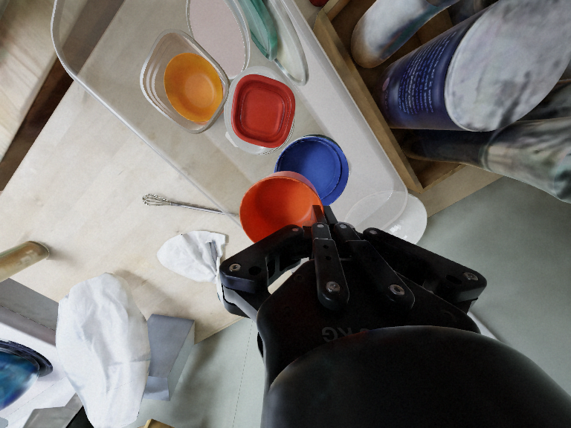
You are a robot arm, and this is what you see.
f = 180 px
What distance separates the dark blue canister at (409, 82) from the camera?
18.1 centimetres.

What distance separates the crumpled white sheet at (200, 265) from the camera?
40.7 centimetres.

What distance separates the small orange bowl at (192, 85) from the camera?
24.9 centimetres.

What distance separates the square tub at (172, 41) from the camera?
20.9 centimetres.

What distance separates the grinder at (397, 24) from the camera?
16.5 centimetres.

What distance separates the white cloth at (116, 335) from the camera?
37.4 centimetres.

